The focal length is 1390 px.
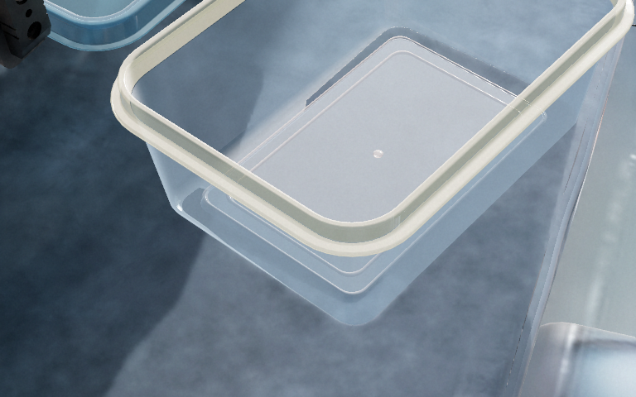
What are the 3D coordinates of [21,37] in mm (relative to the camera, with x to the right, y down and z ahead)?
(-96, -52, 451)

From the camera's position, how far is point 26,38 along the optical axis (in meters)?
0.453

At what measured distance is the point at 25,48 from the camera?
1.492ft

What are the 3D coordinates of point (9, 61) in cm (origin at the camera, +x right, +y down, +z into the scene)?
(-10.3, -4.6, 46.2)

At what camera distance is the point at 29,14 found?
45.0 centimetres

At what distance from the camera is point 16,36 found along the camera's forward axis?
449 mm

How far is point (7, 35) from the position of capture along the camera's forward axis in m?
0.453

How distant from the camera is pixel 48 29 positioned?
46.1 cm

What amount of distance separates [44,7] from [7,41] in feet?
0.055

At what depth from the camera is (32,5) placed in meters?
0.448

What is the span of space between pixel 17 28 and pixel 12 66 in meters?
0.021

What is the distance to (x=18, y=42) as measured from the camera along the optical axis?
45.1 centimetres
